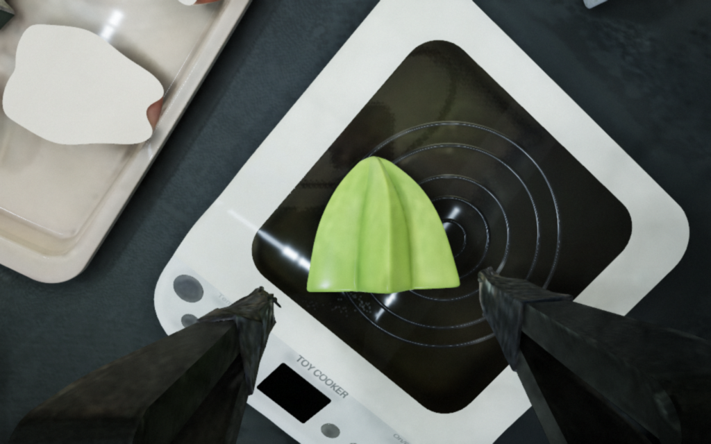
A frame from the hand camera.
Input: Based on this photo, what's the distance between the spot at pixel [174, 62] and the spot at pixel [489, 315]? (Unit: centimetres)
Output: Around 16.2 centimetres
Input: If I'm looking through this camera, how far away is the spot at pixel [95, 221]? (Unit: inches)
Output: Around 7.8 inches
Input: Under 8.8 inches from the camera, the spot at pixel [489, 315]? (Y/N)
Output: Y
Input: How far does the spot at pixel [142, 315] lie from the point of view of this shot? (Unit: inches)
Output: Around 8.6 inches
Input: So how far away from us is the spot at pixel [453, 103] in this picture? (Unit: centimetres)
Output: Around 17.0 centimetres
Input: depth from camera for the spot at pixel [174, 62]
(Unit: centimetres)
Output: Around 19.6 centimetres
